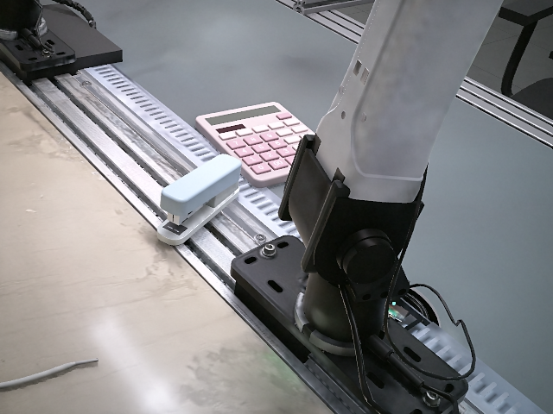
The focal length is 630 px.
[INFO] distance to the light blue stapler at (x=192, y=204) minus distance to the white shoelace at (x=23, y=379): 12.4 cm
[INFO] sensor-to-spot at (x=467, y=320) distance: 53.8 cm
[INFO] the spot at (x=205, y=149) distance from lens: 69.8 cm
[INFO] the spot at (x=470, y=359) distance to camera: 50.3 cm
